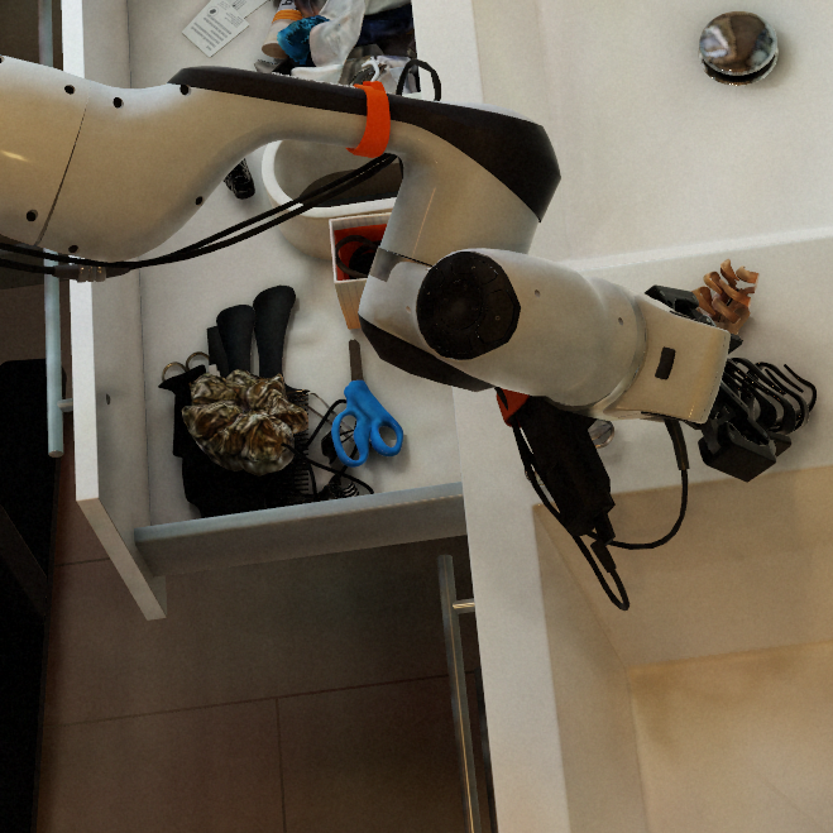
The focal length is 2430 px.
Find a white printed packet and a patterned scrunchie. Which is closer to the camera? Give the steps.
White printed packet: pixel (224, 27), depth ≈ 233.4 cm
Patterned scrunchie: pixel (255, 396), depth ≈ 209.7 cm
Depths: 209.7 < 233.4
Closer to the camera: patterned scrunchie
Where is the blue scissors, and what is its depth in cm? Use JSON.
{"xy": [368, 411], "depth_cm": 211.5}
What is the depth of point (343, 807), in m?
2.643
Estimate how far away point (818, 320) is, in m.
1.830
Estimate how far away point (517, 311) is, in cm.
149.6
